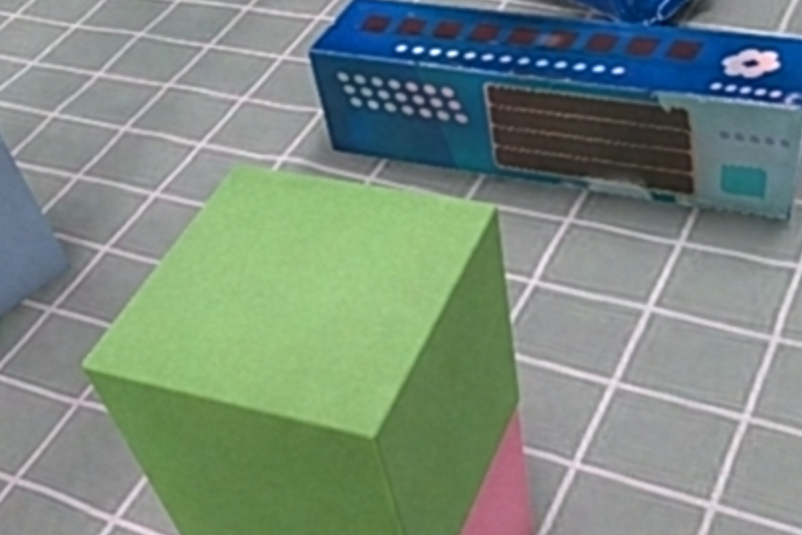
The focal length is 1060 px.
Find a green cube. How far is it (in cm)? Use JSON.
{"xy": [301, 302], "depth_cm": 22.9}
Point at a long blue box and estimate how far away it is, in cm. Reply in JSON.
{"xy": [599, 104], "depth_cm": 41.8}
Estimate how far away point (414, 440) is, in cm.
22.3
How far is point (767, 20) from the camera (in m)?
0.519
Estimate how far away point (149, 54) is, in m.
0.579
